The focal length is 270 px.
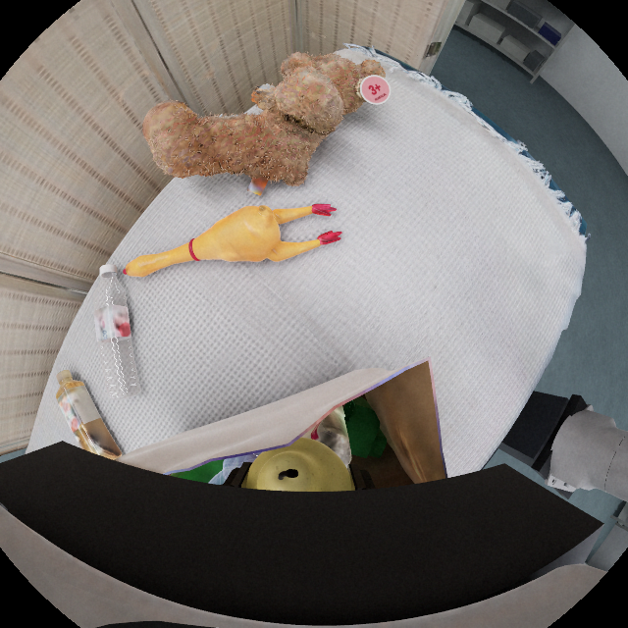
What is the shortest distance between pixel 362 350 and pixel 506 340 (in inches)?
9.68

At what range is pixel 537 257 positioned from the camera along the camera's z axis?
36.9 cm

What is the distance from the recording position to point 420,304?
36.1 cm

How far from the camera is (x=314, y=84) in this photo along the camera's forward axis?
8.07 inches

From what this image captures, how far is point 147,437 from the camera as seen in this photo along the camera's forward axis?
1.127ft

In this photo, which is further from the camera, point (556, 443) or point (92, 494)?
point (556, 443)

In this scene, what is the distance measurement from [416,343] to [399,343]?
0.082 ft

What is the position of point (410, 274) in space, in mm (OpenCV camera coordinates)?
(138, -57, 365)

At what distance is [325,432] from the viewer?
193 millimetres

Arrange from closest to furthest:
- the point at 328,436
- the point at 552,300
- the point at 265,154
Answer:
1. the point at 328,436
2. the point at 265,154
3. the point at 552,300

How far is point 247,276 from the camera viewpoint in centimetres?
36.4

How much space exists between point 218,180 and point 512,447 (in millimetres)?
758

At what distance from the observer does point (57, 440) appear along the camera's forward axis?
33.6 centimetres

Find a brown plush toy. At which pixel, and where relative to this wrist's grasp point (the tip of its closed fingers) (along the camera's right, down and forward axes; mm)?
[275,156], offset (-38, -313, 123)

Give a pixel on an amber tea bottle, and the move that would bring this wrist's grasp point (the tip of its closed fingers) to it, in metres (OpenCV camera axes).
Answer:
(85,428), offset (-0.354, 0.065, 0.122)

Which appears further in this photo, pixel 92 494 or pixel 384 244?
pixel 384 244

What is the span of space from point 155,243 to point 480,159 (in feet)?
1.958

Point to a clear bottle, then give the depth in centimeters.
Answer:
(108, 320), 30.9 centimeters

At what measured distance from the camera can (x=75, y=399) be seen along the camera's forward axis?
0.301 m

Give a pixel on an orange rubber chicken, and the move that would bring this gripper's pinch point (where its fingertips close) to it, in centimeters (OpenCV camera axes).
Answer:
(257, 224), offset (-5.8, -22.5, 13.7)

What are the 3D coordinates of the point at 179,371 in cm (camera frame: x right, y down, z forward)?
(-19.6, 8.4, 35.3)
